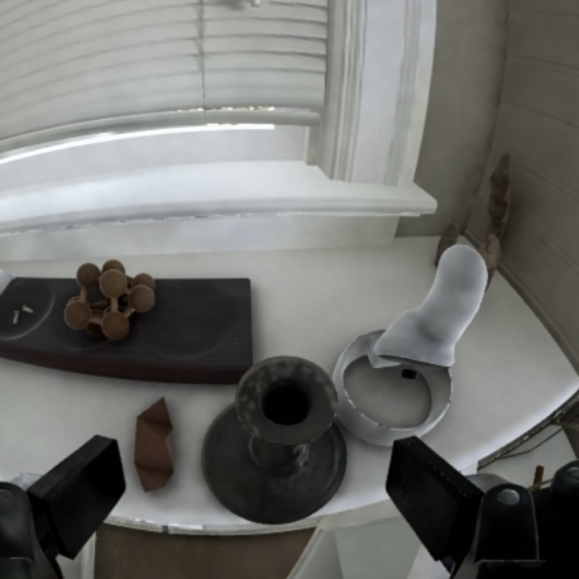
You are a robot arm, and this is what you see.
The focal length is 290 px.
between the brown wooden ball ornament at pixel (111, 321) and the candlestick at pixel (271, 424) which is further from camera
Comparing how far the brown wooden ball ornament at pixel (111, 321) and the candlestick at pixel (271, 424) are from the camera, the farther is the brown wooden ball ornament.

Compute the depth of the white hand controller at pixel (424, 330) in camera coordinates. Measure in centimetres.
As far as I can tell, the white hand controller at pixel (424, 330) is 17.6 centimeters from the camera.

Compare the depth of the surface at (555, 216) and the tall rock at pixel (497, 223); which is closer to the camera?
Of the two, the surface at (555, 216) and the tall rock at pixel (497, 223), the one nearest the camera is the surface at (555, 216).

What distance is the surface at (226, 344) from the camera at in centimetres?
The surface at (226, 344) sits 22.0 centimeters from the camera.

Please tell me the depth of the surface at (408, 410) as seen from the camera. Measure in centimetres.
The depth of the surface at (408, 410) is 20.1 centimeters.

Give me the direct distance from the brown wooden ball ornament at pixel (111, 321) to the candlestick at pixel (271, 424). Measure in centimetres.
Between the brown wooden ball ornament at pixel (111, 321) and the candlestick at pixel (271, 424), the distance is 16.0 centimeters.

